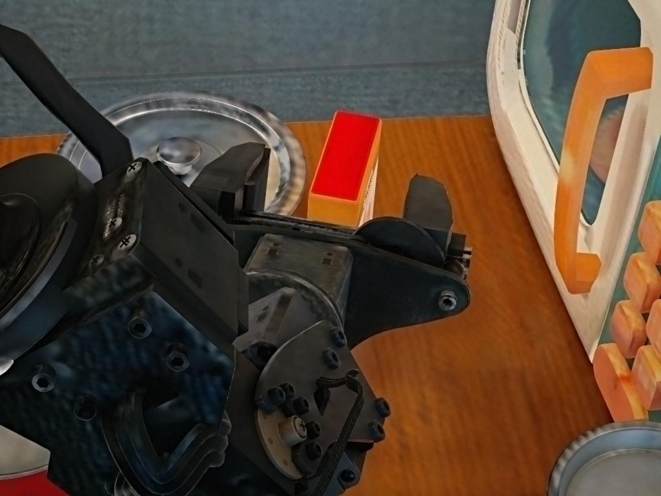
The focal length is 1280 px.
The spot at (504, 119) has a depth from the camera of 55.4 centimeters.
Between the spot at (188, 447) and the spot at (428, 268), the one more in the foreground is the spot at (188, 447).
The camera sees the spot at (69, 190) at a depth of 24.6 centimeters.
